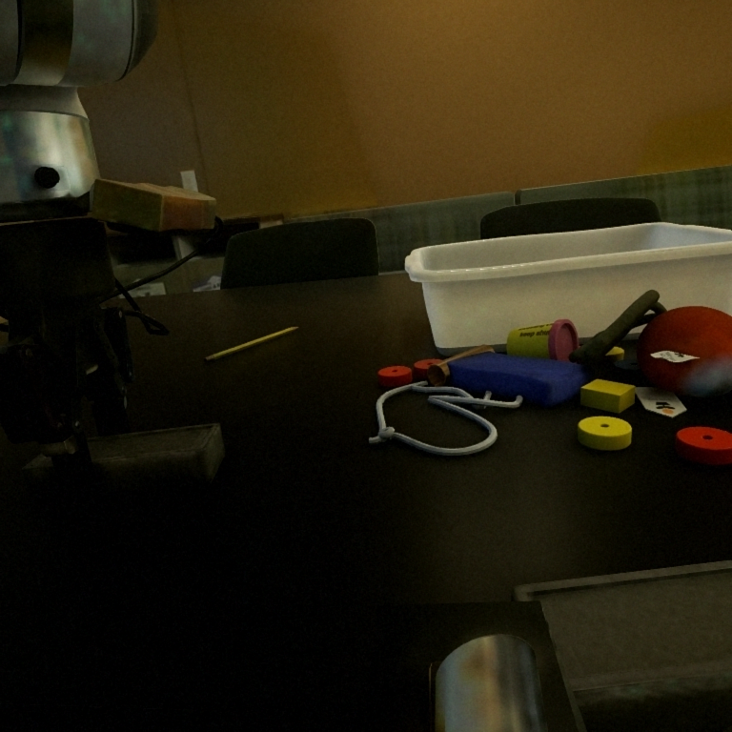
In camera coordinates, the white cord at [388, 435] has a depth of 404 millimetres.
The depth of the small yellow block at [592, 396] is 427 millimetres.
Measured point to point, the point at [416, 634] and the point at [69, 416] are 348 millimetres apart.
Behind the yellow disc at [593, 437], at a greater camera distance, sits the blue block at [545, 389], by 71 millimetres.
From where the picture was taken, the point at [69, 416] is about 334 millimetres away.
